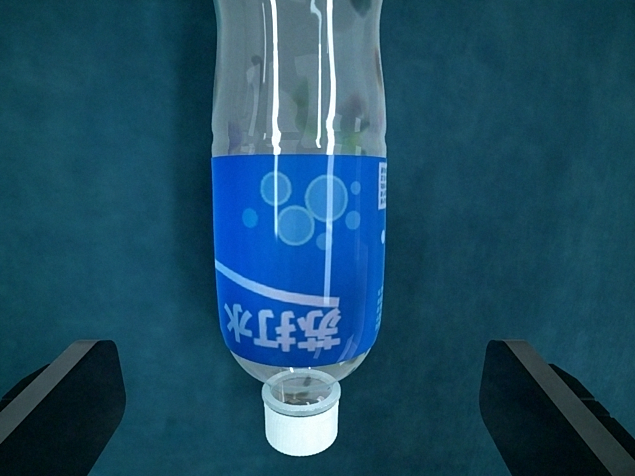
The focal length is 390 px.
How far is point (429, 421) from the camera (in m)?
0.233
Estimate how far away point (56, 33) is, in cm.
13.7
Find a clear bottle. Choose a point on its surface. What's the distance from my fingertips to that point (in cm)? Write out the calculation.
Where the fingertips would meet: pixel (302, 357), depth: about 9.7 cm
Clear bottle: pixel (296, 67), depth: about 11.1 cm
Forward = object depth - fingertip depth = 11.1 - 9.7 = 1.4 cm
Right of the fingertips: about -0.2 cm
Down from the fingertips: about -7.9 cm
Total distance = sqrt(forward^2 + right^2 + down^2) = sqrt(1.4^2 + (-0.2)^2 + (-7.9)^2) = 8.0 cm
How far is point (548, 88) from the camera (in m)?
0.233
